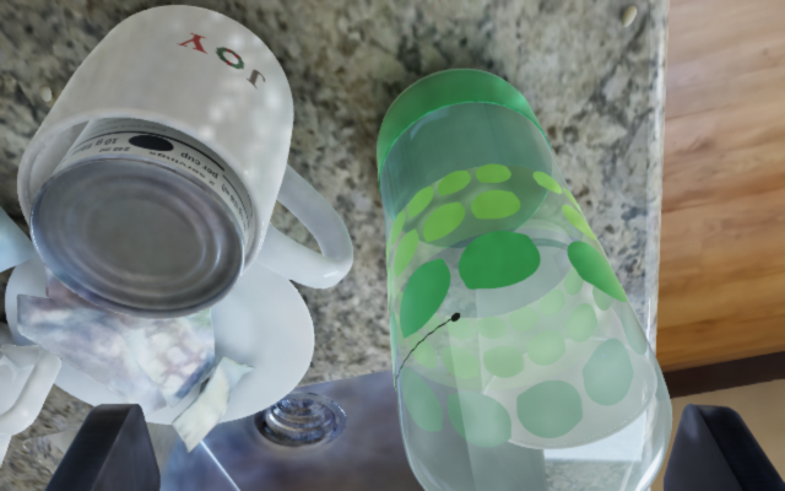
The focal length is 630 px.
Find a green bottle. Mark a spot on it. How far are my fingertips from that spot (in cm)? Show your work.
Where the fingertips would meet: pixel (411, 384), depth ≈ 11.7 cm
Green bottle: pixel (519, 363), depth ≈ 16.3 cm
Forward = object depth − fingertip depth = 16.3 − 11.7 = 4.6 cm
Right of the fingertips ≈ 3.0 cm
Down from the fingertips ≈ 0.5 cm
Total distance = √(forward² + right² + down²) = √(4.6² + 3.0² + 0.5²) = 5.5 cm
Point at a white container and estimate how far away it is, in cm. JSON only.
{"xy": [233, 102], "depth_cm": 23.8}
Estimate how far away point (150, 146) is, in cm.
21.4
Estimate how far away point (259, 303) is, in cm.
40.1
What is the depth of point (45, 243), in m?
0.23
